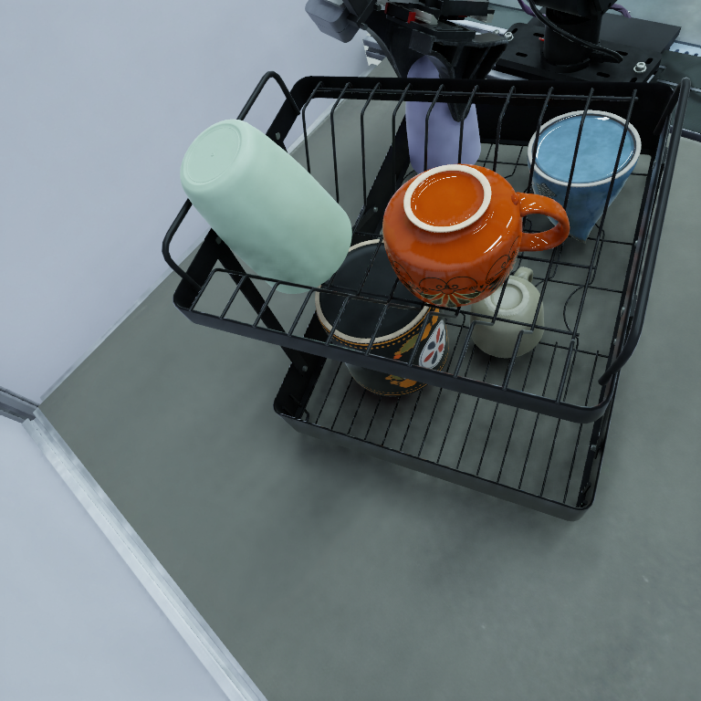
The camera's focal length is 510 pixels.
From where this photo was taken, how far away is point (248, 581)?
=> 475 mm
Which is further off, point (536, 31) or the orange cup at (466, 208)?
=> point (536, 31)
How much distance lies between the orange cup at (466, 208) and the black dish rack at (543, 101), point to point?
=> 107 mm
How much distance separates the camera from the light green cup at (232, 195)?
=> 288 mm
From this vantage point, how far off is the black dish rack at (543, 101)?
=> 326 mm
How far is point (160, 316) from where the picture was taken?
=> 653 mm
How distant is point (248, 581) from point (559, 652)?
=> 268 mm
